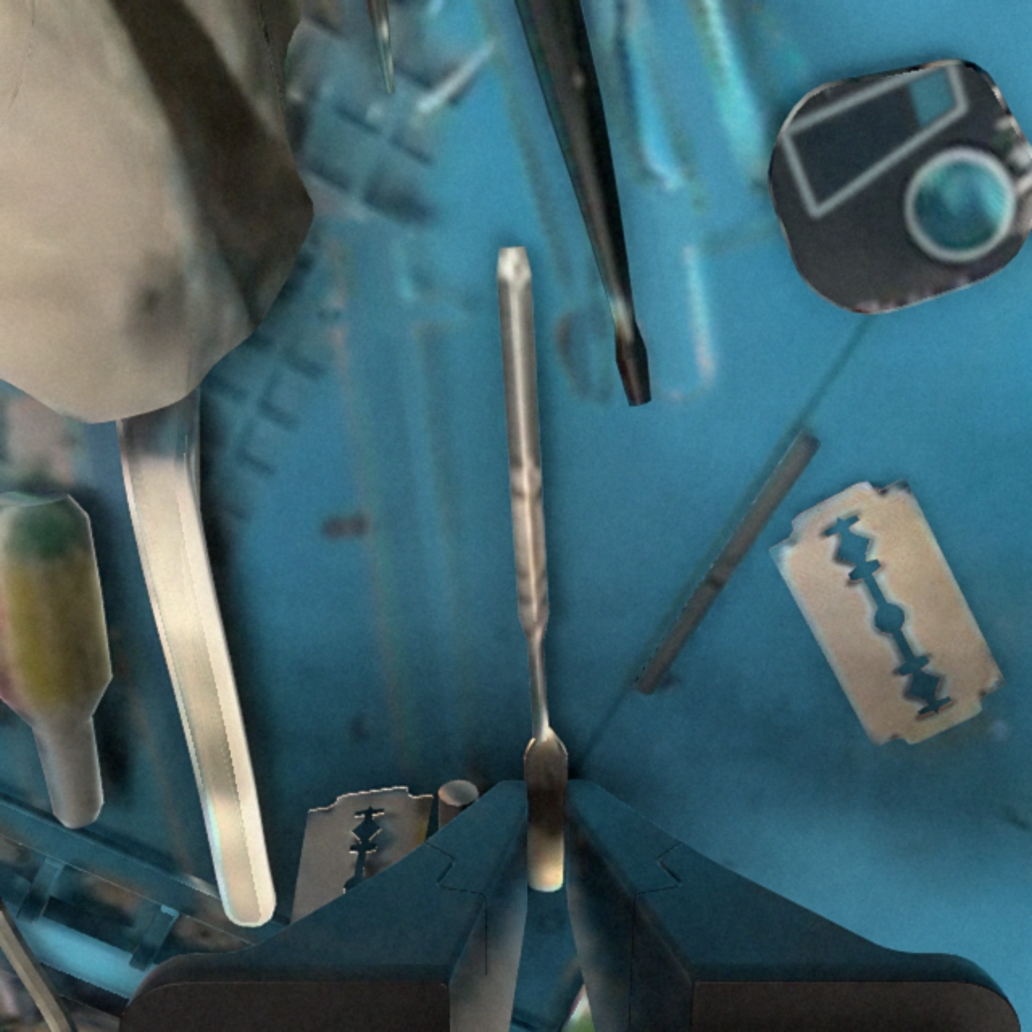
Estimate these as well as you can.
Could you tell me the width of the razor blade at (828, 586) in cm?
around 2.2 cm
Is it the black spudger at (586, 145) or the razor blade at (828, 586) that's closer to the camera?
the black spudger
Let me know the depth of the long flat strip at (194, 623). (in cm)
around 14.3 cm
